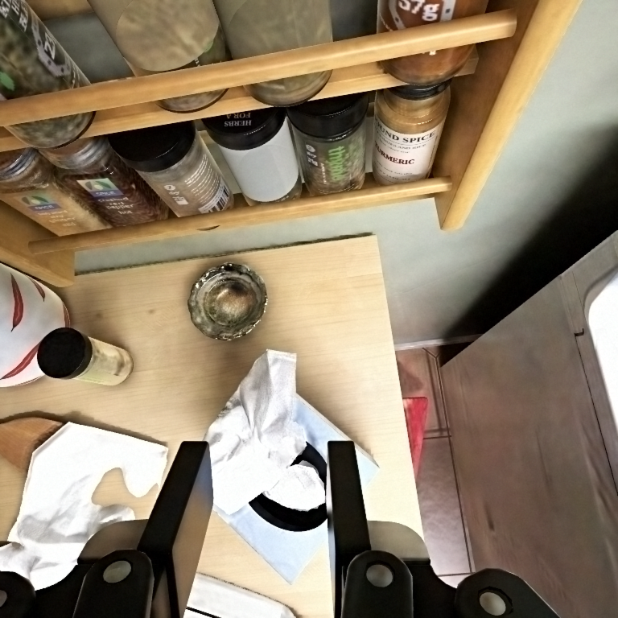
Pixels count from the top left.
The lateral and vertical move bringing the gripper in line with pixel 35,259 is 18.3 cm left and 0.9 cm up.
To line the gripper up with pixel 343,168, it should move 3.3 cm right and 7.1 cm up.
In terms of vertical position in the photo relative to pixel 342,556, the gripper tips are further up.
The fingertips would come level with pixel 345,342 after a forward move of 38.5 cm.
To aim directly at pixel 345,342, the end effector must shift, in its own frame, down.
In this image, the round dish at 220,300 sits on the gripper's left.
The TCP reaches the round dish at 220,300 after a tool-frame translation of 9.5 cm left, 8.9 cm down and 42.4 cm forward.
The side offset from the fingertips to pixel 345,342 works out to 5.3 cm right.
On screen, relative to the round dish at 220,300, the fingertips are lower.
